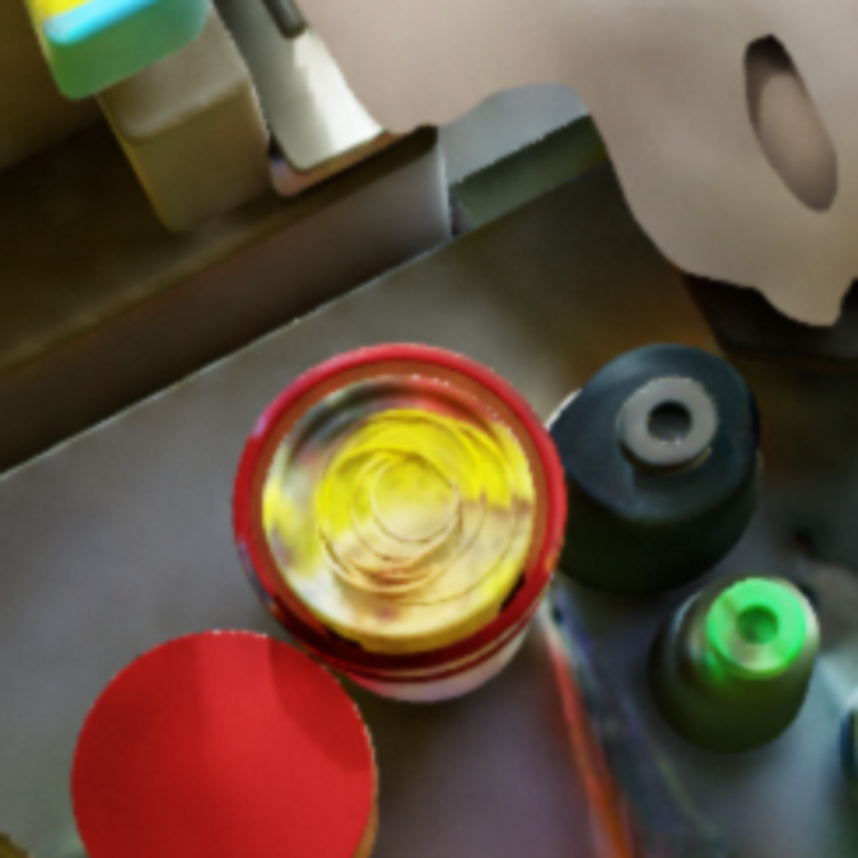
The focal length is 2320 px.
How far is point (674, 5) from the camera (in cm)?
55.0
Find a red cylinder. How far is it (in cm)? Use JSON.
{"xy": [239, 747], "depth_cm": 50.0}
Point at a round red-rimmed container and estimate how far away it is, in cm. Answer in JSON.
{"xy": [369, 478], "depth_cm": 49.9}
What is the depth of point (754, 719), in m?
0.554
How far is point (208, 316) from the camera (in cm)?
61.9
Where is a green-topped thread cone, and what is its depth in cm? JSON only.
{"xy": [733, 684], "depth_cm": 52.8}
